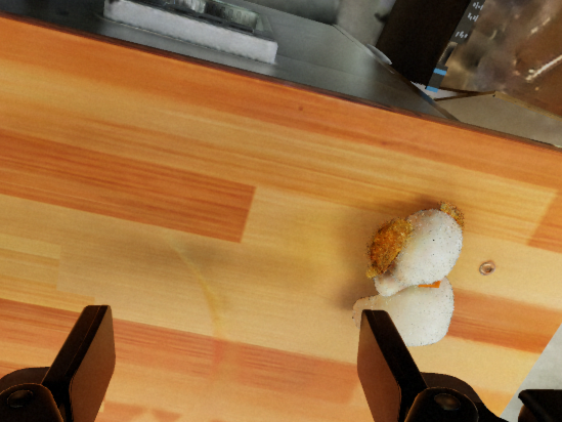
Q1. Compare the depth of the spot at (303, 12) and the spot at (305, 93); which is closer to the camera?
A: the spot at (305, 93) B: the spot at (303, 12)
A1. A

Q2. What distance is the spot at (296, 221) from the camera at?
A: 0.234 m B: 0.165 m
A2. A

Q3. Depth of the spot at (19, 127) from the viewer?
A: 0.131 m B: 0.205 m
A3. B

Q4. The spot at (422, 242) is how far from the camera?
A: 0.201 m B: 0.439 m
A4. A

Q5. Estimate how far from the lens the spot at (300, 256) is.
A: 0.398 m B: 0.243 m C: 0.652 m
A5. B

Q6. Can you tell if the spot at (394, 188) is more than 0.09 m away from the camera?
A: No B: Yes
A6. B

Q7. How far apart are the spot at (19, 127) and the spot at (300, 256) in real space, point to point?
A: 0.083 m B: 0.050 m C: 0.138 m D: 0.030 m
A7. C

